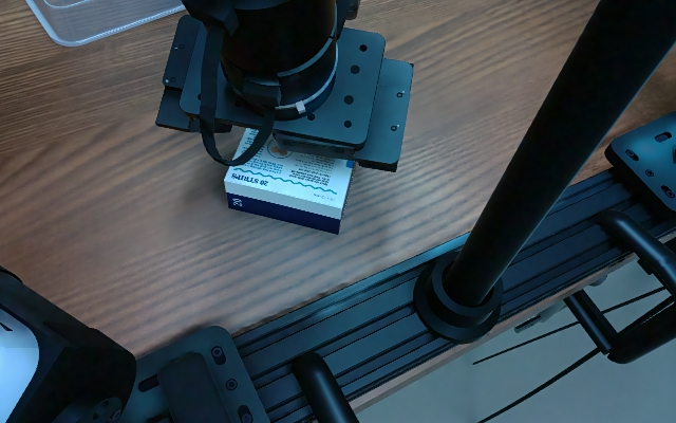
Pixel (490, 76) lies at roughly 481 mm from the camera.
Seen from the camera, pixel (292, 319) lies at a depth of 327 mm.
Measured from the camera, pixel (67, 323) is 174 mm away.
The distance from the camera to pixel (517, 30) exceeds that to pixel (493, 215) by 271 mm.
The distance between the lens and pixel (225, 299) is 351 mm.
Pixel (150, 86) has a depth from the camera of 443 mm.
